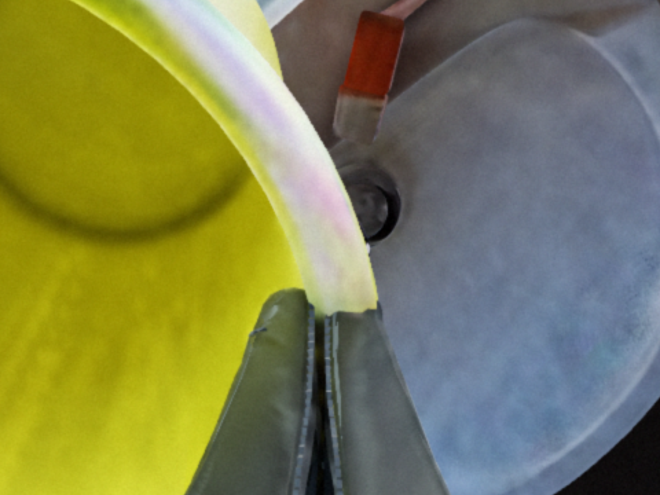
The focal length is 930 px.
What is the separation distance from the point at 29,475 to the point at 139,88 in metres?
0.10

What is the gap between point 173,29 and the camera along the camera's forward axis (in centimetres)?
8.4

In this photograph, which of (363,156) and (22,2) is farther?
(363,156)

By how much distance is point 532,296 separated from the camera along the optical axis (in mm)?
723

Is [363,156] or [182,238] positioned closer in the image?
[182,238]

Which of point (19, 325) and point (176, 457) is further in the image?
point (19, 325)

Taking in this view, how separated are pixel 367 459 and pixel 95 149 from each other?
0.17m

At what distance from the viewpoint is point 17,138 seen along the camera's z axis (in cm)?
22.5

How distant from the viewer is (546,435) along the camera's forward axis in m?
0.67

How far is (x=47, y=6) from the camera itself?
0.21 m

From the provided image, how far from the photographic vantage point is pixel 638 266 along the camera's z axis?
0.66m

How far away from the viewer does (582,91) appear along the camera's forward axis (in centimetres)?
63.0

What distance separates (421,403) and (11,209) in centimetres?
54.6

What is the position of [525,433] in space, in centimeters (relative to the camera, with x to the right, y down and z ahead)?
(14.1, 13.4, 68.4)

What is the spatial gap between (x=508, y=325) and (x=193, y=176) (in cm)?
53.5

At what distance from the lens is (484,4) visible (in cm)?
56.3

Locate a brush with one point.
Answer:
[362,77]

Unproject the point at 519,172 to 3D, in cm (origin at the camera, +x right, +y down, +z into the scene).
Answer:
(14.4, -5.7, 71.3)
